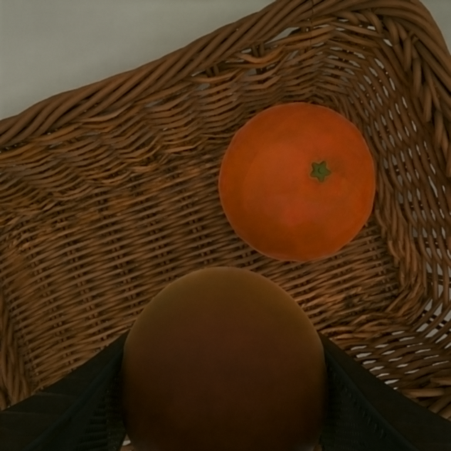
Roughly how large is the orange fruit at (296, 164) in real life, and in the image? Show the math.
Real span ≈ 6.8 cm
Edges: (296, 102), (296, 261)
Apparent span = 261 - 102 = 159 px
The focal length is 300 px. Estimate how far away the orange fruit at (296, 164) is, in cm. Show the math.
Depth = focal length · real span / apparent span = 300 · 6.8 / 159 = 12.8 cm
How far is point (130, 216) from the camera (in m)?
0.18
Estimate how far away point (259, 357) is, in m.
0.07
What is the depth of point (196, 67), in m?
0.14
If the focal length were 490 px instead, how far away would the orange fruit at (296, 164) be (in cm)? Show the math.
Depth = focal length · real span / apparent span = 490 · 6.8 / 159 = 21.0 cm
